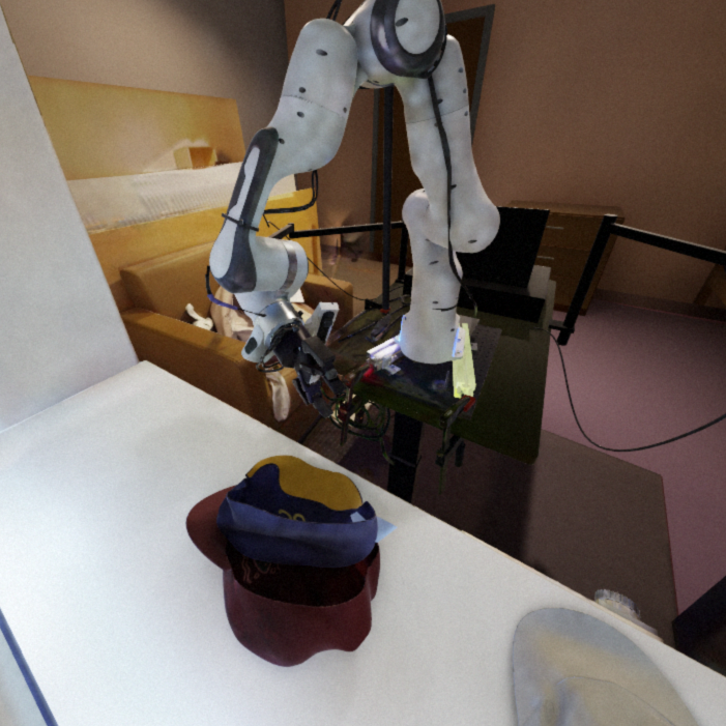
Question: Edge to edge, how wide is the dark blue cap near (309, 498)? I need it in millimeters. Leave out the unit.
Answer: 176

